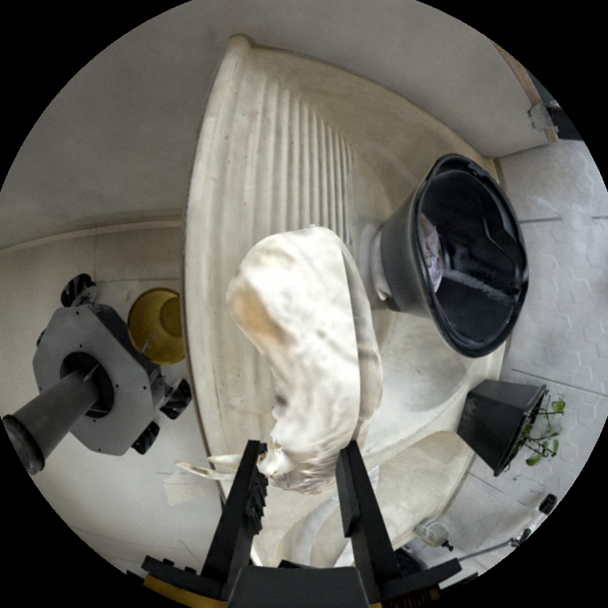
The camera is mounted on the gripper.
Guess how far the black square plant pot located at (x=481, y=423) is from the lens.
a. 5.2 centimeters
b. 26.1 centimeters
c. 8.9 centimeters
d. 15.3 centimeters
b.
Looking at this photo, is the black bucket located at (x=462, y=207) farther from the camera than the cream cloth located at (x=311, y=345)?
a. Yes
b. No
a.
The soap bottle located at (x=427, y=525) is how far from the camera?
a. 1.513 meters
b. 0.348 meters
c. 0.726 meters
b.
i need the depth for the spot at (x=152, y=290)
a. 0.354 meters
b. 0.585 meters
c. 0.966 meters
b.
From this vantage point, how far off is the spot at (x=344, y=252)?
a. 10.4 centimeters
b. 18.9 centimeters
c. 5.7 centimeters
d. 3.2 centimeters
a.
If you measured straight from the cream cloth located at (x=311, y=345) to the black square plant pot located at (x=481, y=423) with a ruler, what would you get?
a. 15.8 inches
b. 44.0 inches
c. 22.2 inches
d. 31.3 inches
a.
